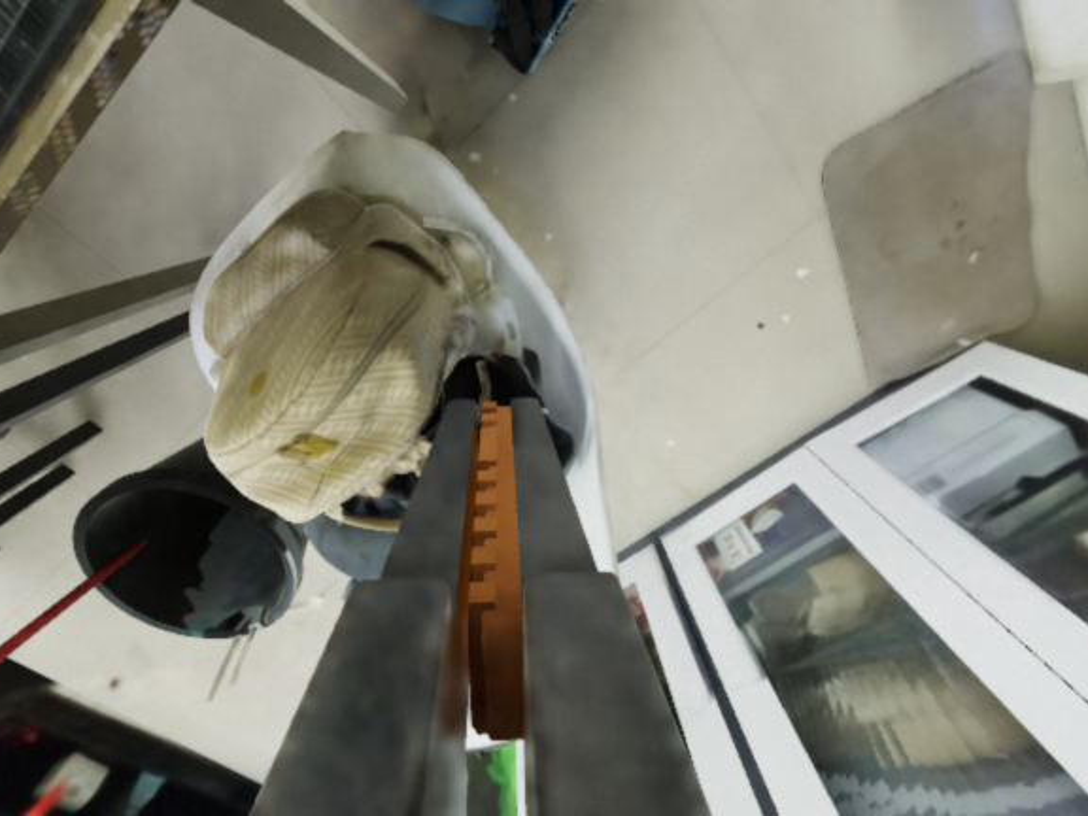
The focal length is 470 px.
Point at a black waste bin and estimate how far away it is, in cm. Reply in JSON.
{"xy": [244, 548], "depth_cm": 116.2}
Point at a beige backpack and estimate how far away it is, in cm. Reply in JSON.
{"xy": [320, 388], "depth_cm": 37.0}
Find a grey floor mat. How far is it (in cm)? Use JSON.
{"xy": [892, 195], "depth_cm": 97.8}
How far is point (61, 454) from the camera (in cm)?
108.1
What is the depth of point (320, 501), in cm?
42.7
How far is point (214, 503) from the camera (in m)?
1.19
